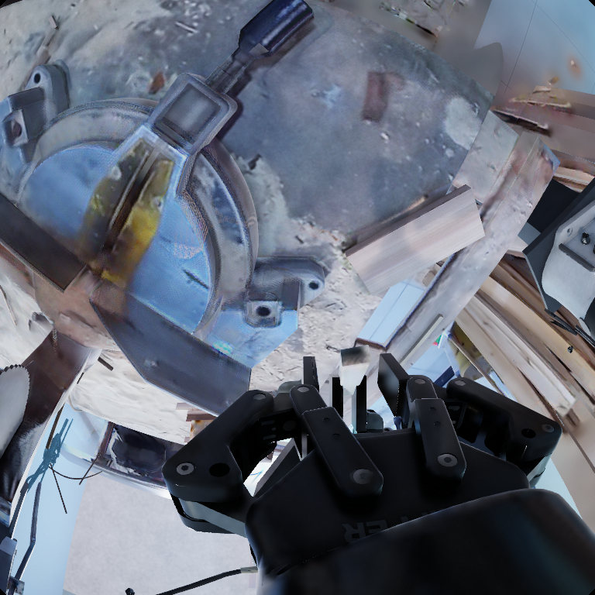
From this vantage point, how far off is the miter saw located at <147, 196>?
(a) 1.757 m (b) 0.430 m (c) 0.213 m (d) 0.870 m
c

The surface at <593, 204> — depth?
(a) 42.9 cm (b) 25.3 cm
b

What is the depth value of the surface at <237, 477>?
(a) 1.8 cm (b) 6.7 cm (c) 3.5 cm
b

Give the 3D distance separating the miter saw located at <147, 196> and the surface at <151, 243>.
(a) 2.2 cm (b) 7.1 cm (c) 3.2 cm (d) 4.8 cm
d

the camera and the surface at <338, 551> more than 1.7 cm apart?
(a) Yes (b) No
a

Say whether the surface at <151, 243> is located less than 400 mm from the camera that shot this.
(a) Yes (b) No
a

